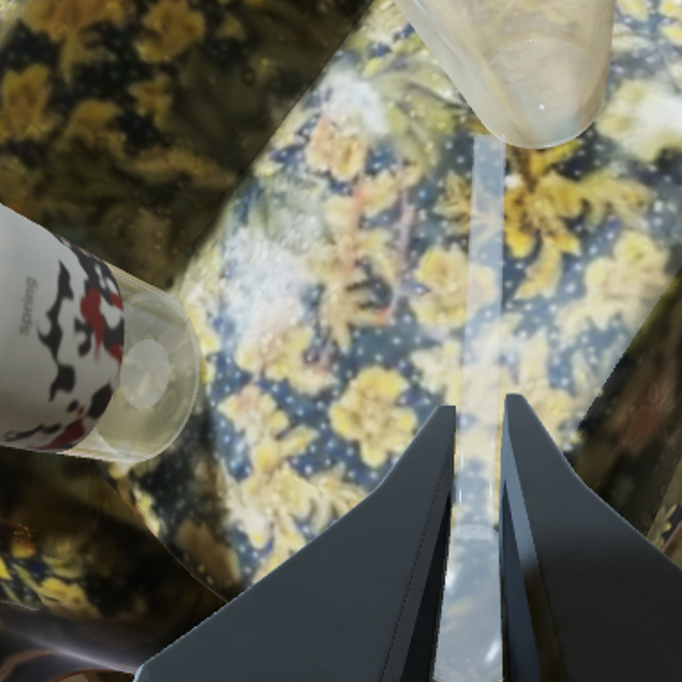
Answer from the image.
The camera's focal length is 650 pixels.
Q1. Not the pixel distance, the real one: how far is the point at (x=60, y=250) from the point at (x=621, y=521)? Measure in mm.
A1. 181 mm

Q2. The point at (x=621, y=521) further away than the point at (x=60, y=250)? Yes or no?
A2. no

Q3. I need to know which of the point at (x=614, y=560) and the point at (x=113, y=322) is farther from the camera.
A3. the point at (x=113, y=322)

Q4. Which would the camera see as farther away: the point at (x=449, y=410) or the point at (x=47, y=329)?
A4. the point at (x=47, y=329)

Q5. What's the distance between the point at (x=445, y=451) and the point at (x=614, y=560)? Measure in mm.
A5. 37 mm

